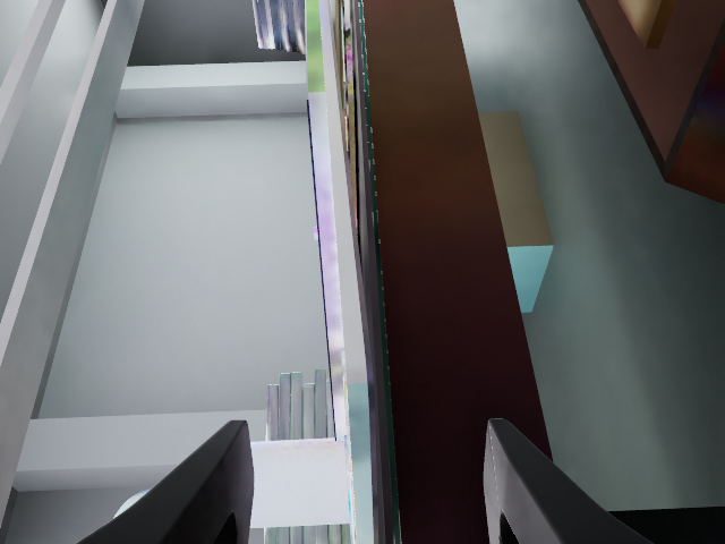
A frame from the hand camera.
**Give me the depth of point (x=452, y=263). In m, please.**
about 0.165m

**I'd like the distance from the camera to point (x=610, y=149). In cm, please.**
about 194.2cm

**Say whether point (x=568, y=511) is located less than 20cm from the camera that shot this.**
yes

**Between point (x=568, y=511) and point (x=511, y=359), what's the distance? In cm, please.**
about 7.3cm

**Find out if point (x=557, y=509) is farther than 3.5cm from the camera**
yes

